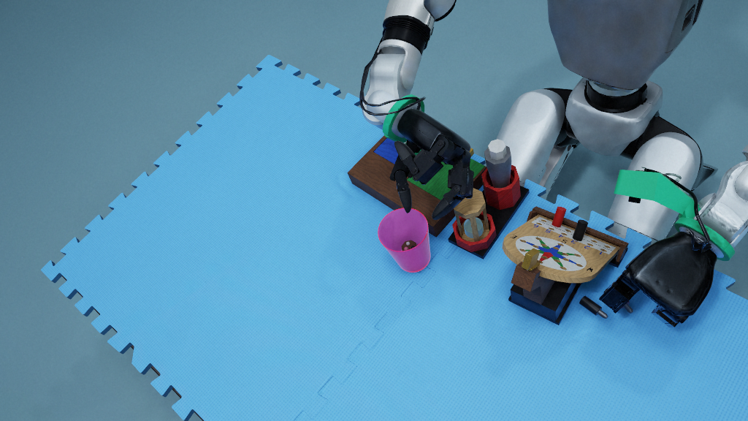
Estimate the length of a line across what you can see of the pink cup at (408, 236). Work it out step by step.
Real size ≈ 9.8 cm
Edge pixels: (389, 212), (428, 262)
Apparent size = sqrt((428 - 389)^2 + (262 - 212)^2) = 63 px
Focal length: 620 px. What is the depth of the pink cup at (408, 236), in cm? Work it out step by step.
Depth = focal length * real size / apparent size = 620 * 9.8 / 63 = 96.4 cm
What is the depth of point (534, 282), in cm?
74.3
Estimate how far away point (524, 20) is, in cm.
171.4
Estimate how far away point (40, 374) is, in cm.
146.2
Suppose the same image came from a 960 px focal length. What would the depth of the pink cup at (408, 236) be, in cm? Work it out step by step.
Depth = focal length * real size / apparent size = 960 * 9.8 / 63 = 149.3 cm
